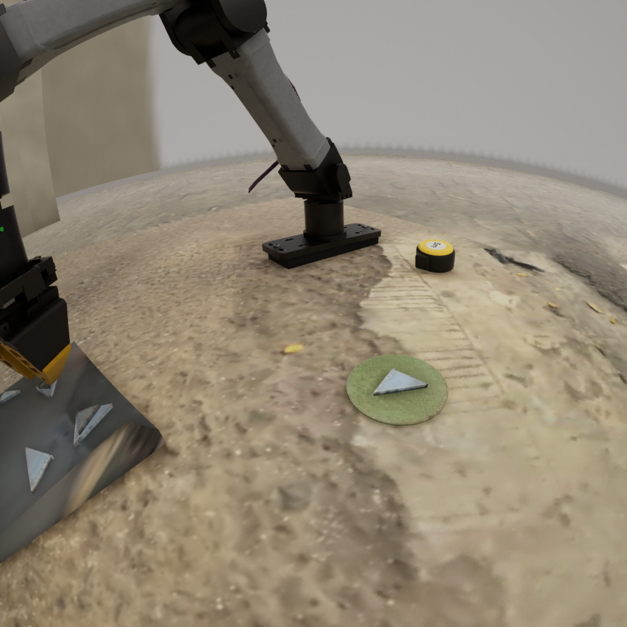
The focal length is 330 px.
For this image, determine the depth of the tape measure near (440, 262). 41.7 centimetres
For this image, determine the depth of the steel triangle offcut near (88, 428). 17.8 centimetres
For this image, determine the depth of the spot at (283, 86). 31.6 centimetres
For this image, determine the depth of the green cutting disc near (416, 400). 22.6 centimetres
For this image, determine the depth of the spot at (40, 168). 116.7 centimetres
